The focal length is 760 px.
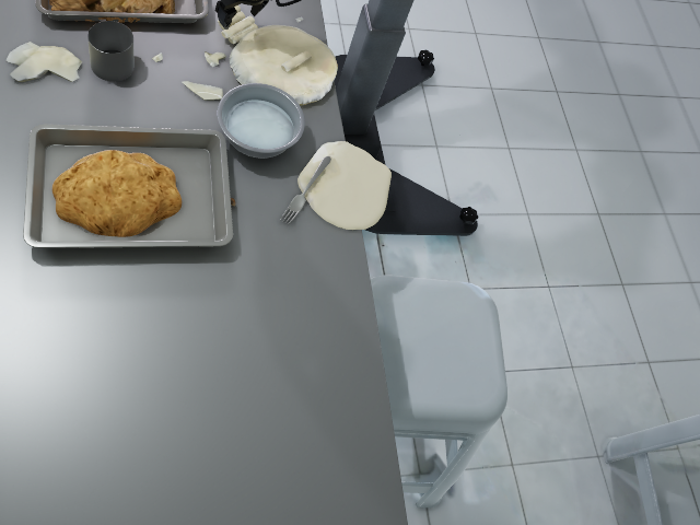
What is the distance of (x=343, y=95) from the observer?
251.8 centimetres

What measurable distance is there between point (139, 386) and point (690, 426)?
5.066ft

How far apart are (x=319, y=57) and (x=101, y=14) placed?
49.4 centimetres

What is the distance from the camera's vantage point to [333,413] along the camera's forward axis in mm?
1414

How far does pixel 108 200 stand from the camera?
1.459 meters

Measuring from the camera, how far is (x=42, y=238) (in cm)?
144.4

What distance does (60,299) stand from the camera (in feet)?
4.589

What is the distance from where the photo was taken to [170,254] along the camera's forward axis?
4.896 ft

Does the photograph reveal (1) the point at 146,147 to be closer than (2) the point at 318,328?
No

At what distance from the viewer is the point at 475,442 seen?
5.929 ft

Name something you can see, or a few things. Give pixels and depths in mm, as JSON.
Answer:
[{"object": "round dough sheets", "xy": [321, 66], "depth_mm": 1768}, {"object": "plastic stool", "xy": [653, 440], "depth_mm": 2247}, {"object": "steel tray", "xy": [182, 12], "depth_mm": 1794}]

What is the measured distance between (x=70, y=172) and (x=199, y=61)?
1.420 ft

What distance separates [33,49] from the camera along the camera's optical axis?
1.643 m

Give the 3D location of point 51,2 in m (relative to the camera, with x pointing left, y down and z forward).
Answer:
(0.666, -0.580, 1.702)

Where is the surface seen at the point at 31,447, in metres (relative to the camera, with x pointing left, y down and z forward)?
(0.530, 0.308, 1.266)

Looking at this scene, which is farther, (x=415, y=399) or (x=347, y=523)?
(x=415, y=399)

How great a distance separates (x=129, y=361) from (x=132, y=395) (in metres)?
0.064

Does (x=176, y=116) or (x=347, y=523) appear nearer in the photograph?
(x=347, y=523)
